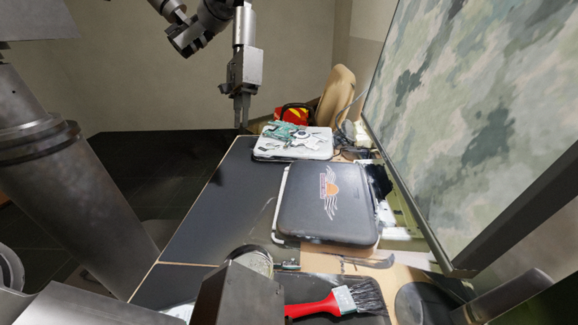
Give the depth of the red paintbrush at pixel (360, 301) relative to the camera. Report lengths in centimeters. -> Looks like 30.5 cm.
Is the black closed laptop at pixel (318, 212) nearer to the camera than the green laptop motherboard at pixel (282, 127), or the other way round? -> The black closed laptop is nearer the lens.
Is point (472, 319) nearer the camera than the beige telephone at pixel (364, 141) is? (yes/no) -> Yes.
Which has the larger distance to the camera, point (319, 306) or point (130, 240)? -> Point (130, 240) is more distant.
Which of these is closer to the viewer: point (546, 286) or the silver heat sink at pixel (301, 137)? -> Point (546, 286) is closer to the camera.
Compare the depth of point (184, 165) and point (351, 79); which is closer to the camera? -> The closer one is point (351, 79).
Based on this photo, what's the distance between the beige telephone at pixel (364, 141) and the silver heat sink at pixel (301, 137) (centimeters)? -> About 20.3 cm.
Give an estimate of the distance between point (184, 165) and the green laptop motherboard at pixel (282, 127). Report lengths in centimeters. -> Estimated: 168.4 cm.
